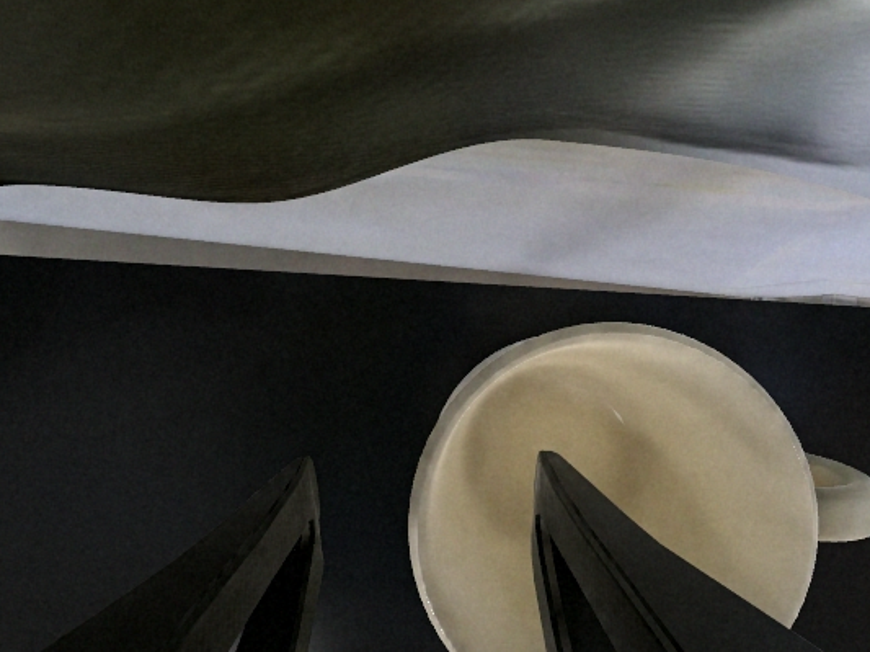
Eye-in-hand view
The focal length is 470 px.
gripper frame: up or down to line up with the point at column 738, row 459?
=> Move down.
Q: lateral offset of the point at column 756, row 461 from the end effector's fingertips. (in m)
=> 0.080m to the right.
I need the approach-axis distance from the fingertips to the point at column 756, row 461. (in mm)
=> 11mm forward.
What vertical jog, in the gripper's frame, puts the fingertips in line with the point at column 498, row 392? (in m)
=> Move 0.018m down.
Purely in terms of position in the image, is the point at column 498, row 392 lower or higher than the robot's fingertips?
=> The point at column 498, row 392 is higher in the image.
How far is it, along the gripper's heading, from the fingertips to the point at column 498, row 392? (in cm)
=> That'd be 5.6cm.
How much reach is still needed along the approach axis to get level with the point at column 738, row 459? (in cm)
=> Still 1.6cm.
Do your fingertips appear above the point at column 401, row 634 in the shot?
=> Yes.
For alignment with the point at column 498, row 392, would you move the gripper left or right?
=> Right, I think.
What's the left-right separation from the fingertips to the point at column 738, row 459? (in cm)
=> Best guess: 8.0cm to the right.
